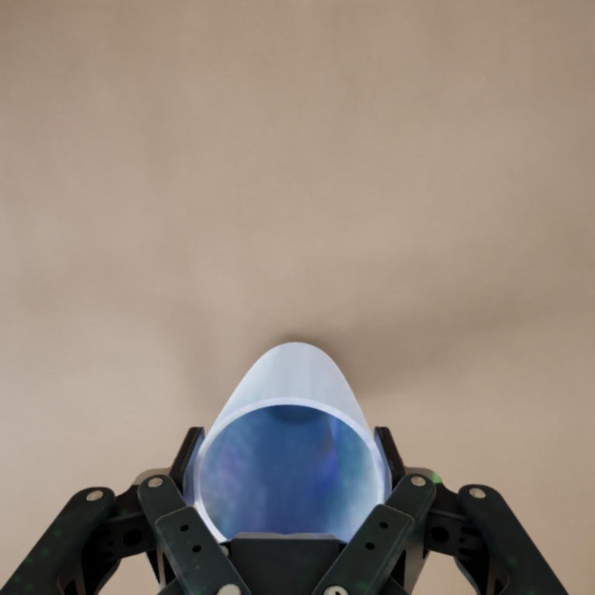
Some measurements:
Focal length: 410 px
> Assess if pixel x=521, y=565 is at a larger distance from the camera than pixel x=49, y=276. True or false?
False.
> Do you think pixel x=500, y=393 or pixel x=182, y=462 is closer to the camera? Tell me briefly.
Should be pixel x=182, y=462.
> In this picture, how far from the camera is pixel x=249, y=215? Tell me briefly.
Approximately 261mm.
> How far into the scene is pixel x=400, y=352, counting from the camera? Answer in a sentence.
The camera is 273mm from pixel x=400, y=352.
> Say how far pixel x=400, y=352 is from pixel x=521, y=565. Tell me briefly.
Around 168mm.
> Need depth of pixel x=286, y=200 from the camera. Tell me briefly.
Roughly 258mm from the viewpoint.
